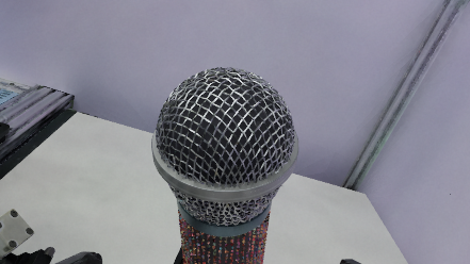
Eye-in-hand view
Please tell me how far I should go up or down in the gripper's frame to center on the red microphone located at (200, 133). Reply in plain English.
The TCP, moving up or down in the gripper's frame to center on the red microphone located at (200, 133), needs to go 3.6cm up.
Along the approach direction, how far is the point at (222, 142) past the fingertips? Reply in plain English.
Moving straight along its axis, the tool tip reaches the level of the point at (222, 142) after 1.0cm.
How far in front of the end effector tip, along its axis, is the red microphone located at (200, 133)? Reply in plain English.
The approach depth from the fingertips to the red microphone located at (200, 133) is about 1.2cm.
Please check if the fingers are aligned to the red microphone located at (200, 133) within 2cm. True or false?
False
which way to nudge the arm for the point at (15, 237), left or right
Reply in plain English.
From the hand's current position, the point at (15, 237) is to the left.
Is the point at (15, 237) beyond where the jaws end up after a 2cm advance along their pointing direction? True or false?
True
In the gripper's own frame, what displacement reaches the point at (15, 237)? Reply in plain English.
Using the gripper's own axes, the move from the fingertips to the point at (15, 237) is 10.3cm left, 5.0cm down and 4.6cm forward.
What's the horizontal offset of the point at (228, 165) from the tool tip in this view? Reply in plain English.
To line the gripper up with the point at (228, 165), it needs to move 0.4cm right.
